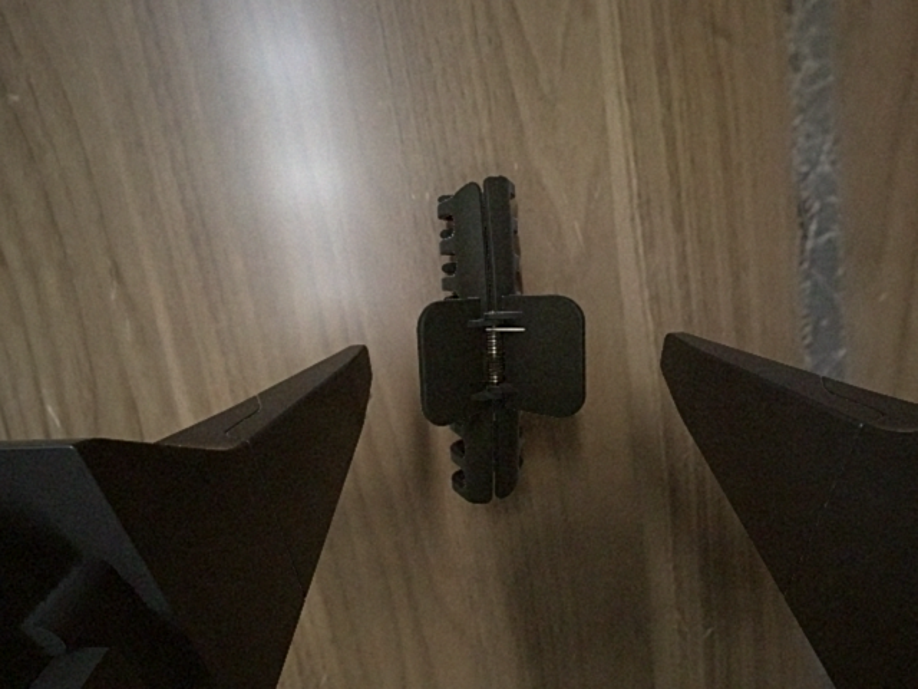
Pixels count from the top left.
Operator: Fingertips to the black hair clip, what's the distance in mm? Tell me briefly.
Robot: About 11 mm from the black hair clip.
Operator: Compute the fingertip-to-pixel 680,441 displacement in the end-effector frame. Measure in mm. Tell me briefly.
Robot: Head 77 mm to the right, 62 mm down and 44 mm forward.
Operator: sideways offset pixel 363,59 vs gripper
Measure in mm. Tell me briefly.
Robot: That's 50 mm to the left.
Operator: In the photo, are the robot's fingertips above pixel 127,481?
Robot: Yes.
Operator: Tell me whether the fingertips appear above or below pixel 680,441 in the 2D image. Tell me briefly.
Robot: In the 2D image, the fingertips are above pixel 680,441.
